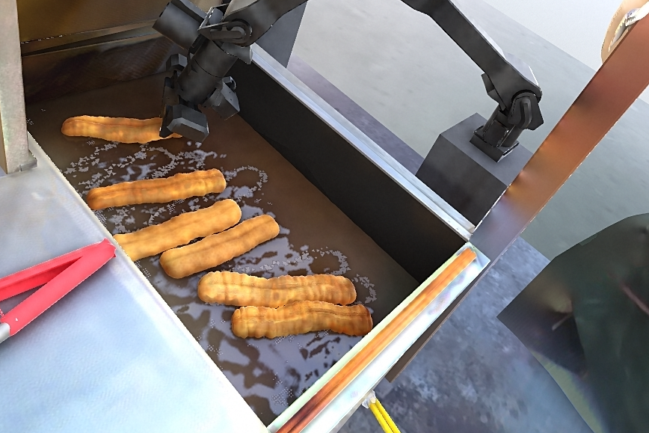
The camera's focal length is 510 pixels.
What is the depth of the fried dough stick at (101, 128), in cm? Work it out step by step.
Actual span ≈ 15.3 cm
Edge pixels: (62, 127), (159, 130)
Span in the image = √((159 - 62)² + (130 - 127)²) = 97 px
Depth = focal length · actual span / span in the image = 510 · 15.3 / 97 = 80.4 cm
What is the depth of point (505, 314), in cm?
183.6
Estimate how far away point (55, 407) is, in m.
0.429
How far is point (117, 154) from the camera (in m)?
0.841
